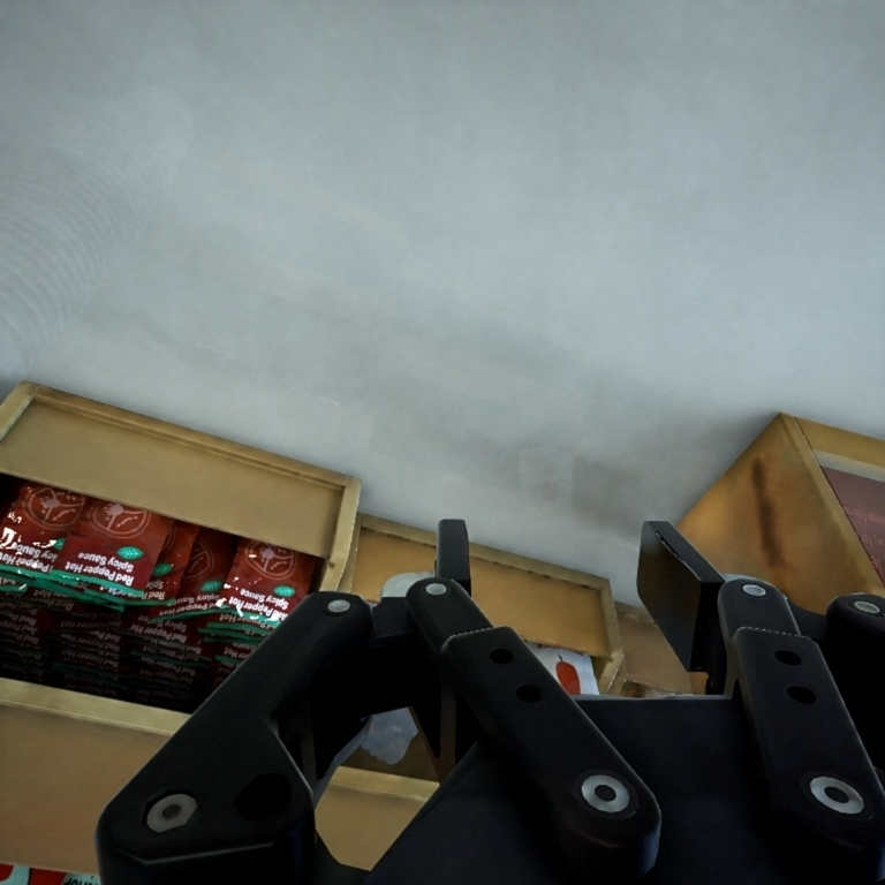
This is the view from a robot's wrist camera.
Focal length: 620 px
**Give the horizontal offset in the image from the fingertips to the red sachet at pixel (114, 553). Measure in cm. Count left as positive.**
16.7

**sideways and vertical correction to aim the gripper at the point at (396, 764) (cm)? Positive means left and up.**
5.7, -24.2

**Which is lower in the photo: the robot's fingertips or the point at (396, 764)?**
the point at (396, 764)

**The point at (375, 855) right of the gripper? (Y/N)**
N

